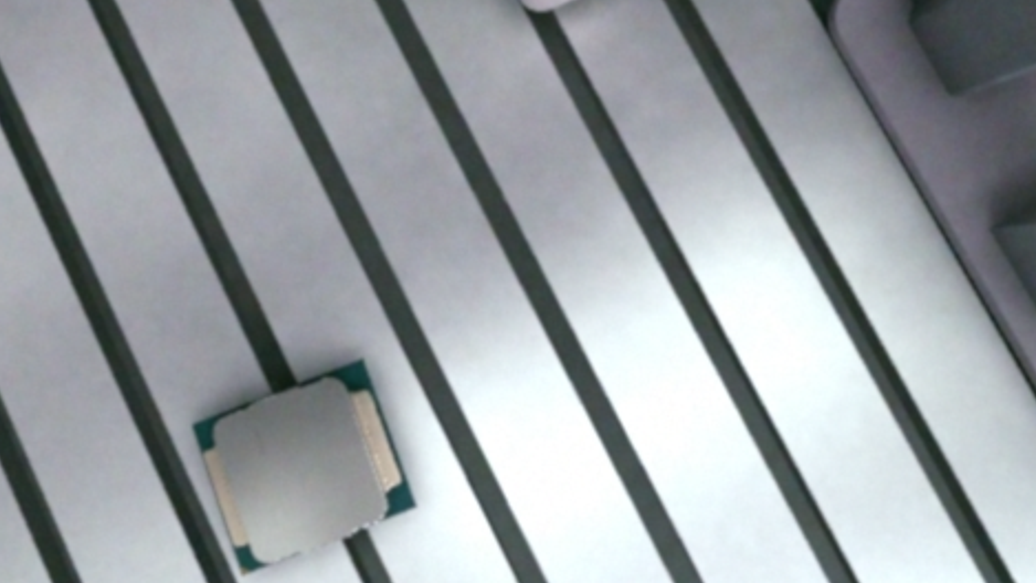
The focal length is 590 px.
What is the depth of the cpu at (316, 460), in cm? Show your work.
True span ≈ 5.3 cm
Edges: (216, 498), (390, 434)
Span in the image = √((390 - 216)² + (498 - 434)²) = 185 px
Depth = focal length × true span / span in the image = 590 × 5.3 / 185 = 16.9 cm
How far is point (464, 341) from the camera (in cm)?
17.5
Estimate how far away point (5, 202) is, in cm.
17.9
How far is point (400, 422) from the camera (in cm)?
17.3
